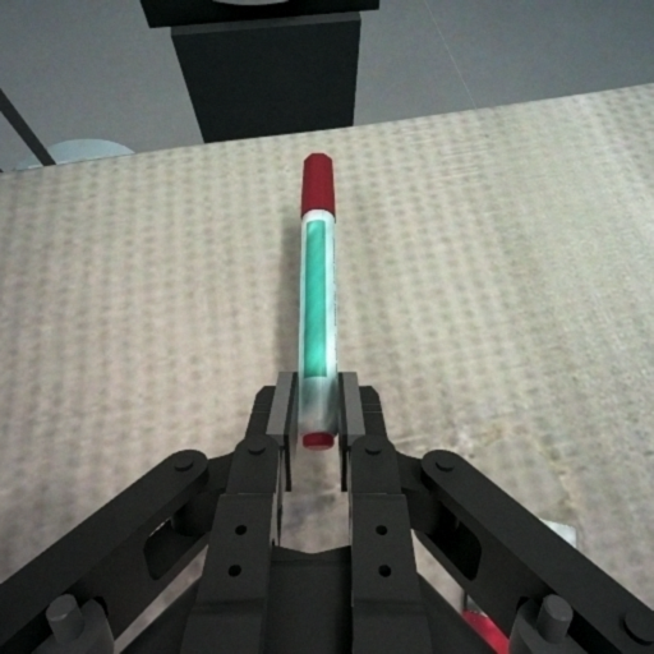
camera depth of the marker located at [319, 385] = 0.163 meters.
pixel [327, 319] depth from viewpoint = 0.176 meters.
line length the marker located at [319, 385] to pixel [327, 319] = 0.028 meters.
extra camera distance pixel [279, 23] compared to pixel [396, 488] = 0.223 meters.
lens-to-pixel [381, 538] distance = 0.090 meters.
